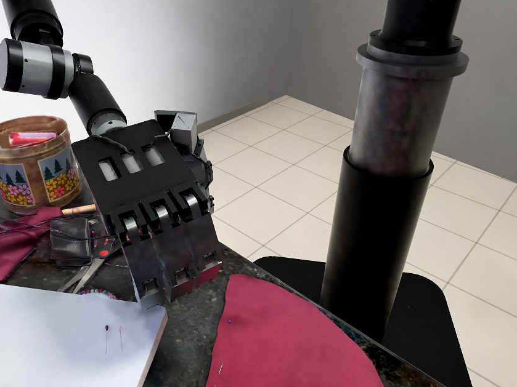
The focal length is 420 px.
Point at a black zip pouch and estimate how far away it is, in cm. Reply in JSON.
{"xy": [65, 254], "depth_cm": 65.2}
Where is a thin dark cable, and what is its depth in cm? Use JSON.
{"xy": [47, 228], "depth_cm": 69.0}
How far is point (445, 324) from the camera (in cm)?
110.7
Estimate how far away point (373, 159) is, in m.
0.705
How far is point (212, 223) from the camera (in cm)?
41.9
